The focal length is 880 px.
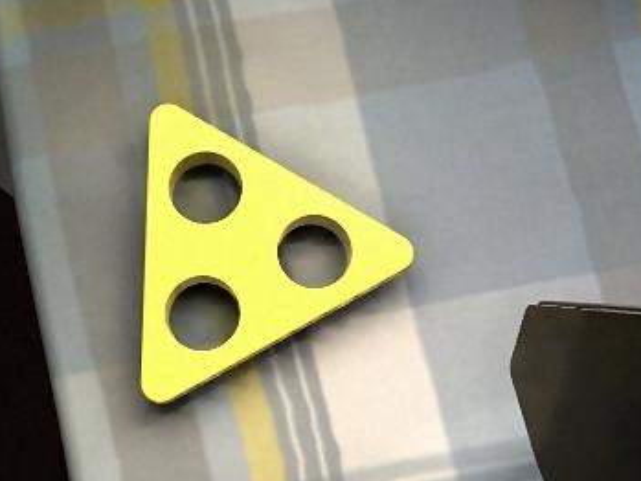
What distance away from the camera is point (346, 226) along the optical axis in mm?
152

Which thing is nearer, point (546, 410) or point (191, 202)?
point (546, 410)

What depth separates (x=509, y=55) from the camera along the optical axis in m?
0.171

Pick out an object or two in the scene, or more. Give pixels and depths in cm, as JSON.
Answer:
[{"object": "yellow triangle", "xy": [239, 241], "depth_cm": 15.0}]

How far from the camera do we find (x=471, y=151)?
16.6 centimetres

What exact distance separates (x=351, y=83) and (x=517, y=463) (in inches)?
2.94

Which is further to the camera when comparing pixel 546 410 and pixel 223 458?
pixel 223 458

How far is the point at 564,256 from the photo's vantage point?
0.540ft

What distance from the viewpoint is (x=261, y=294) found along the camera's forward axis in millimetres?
149

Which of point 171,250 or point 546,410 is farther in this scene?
point 171,250

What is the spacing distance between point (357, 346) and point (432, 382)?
0.015 meters

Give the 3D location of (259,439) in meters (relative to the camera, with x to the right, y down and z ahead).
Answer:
(-0.011, 0.035, 0.153)

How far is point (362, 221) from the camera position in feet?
0.501

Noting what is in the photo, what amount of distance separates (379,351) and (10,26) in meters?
0.092

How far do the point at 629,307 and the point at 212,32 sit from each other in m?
0.105

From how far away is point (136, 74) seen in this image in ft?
0.538

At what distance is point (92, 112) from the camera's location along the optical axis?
16.2 centimetres

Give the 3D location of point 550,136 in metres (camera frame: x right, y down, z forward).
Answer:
(0.042, -0.019, 0.168)
